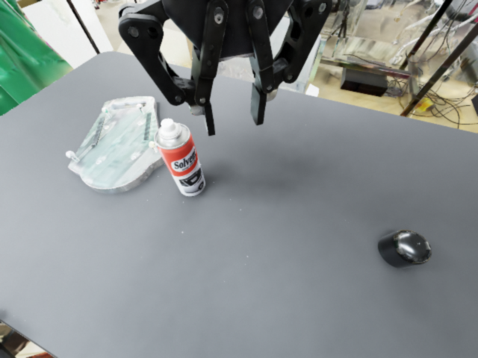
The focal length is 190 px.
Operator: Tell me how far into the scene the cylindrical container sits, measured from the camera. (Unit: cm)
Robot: ~26.9 cm
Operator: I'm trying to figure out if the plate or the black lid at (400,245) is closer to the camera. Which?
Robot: the black lid
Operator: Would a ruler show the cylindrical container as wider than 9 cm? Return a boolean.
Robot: false
